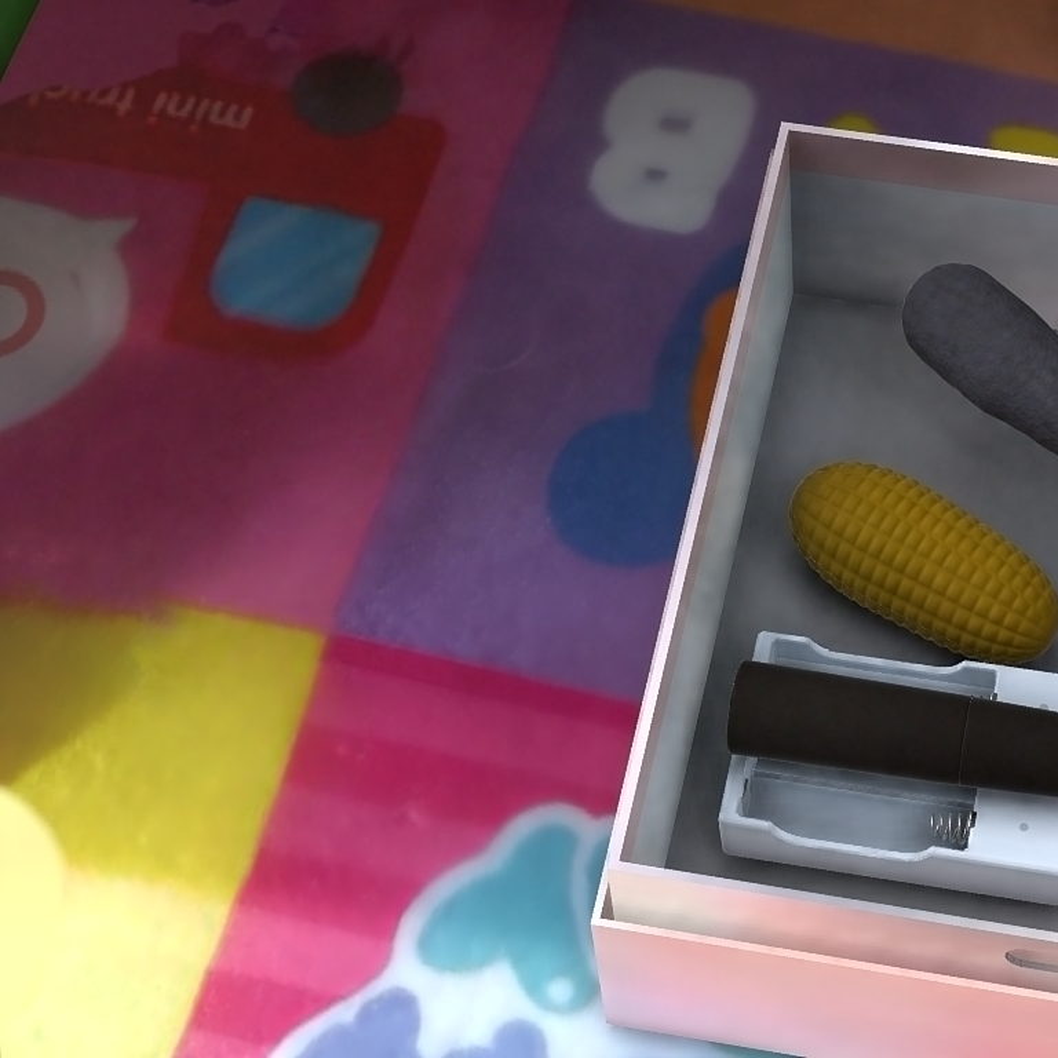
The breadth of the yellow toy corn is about 1in.
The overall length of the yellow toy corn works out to 3in.
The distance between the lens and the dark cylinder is 29in.
